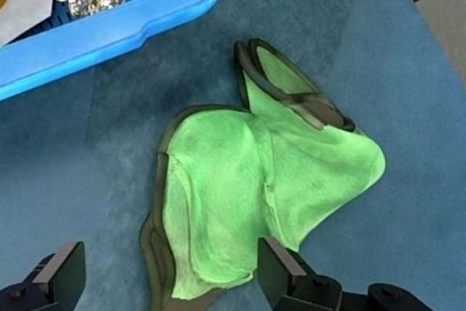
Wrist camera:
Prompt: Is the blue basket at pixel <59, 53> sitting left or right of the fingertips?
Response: Looks like left.

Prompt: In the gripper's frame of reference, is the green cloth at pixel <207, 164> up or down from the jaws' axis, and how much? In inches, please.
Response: The gripper should go 1.1 in up.

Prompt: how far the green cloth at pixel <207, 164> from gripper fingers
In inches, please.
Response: 3.8 in in a straight line.

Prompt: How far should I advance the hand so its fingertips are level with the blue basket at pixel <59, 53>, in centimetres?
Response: The blue basket at pixel <59, 53>: 1.7 cm.

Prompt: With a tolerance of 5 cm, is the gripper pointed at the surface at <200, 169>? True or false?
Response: True

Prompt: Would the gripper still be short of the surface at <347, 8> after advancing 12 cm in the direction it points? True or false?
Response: True

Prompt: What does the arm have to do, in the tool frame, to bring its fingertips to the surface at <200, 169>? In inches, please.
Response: Move 0.8 in right, 1.0 in up and 3.5 in forward.

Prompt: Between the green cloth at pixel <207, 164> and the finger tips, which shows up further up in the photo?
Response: The green cloth at pixel <207, 164> is further up in the photo.

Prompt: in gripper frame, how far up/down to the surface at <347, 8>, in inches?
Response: It's 6.4 in up.

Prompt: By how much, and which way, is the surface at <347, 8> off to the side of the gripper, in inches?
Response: For the surface at <347, 8>: 6.6 in right.

